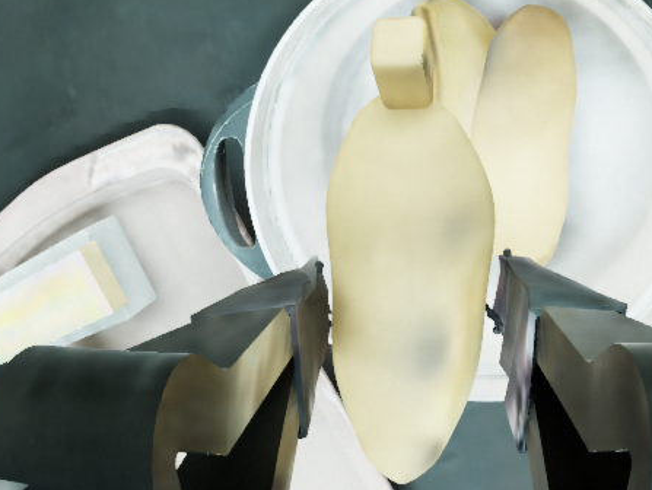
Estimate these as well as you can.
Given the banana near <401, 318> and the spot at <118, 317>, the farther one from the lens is the spot at <118, 317>.
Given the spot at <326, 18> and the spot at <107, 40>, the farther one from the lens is the spot at <107, 40>.
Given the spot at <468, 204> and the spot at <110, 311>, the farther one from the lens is the spot at <110, 311>.
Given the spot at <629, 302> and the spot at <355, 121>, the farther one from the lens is the spot at <629, 302>.
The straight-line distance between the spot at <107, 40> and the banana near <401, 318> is 17.5 centimeters.
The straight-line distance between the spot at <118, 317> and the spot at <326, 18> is 13.9 centimeters.
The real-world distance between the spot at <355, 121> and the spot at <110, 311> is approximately 14.8 centimeters.
